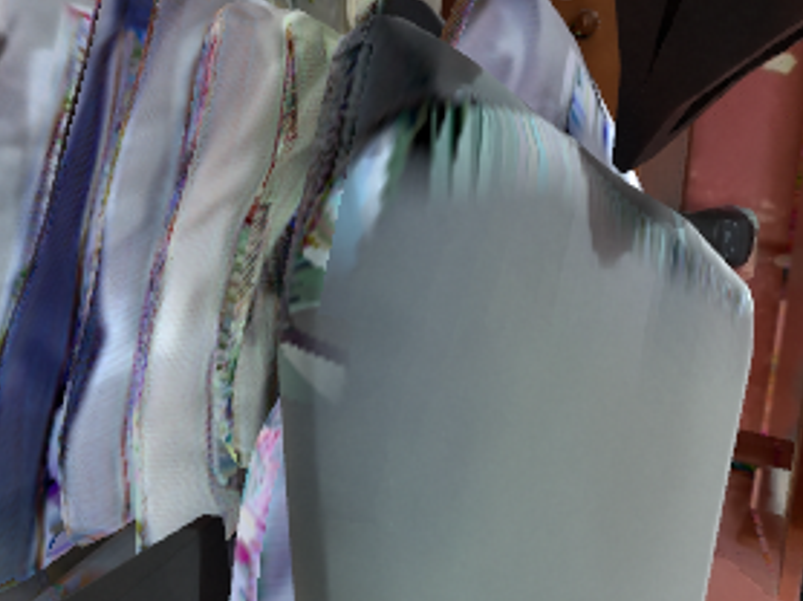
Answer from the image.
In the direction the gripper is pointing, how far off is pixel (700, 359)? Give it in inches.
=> about 3.9 inches
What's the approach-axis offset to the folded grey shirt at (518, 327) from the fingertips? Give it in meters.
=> about 0.012 meters
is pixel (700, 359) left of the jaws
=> no
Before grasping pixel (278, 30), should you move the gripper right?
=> no
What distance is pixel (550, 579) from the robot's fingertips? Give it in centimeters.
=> about 1.3 centimeters
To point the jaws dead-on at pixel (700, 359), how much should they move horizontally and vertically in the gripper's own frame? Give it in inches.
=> 2.0 inches to the right and 0.9 inches down
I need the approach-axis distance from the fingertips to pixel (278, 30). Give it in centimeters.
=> about 13.5 centimeters
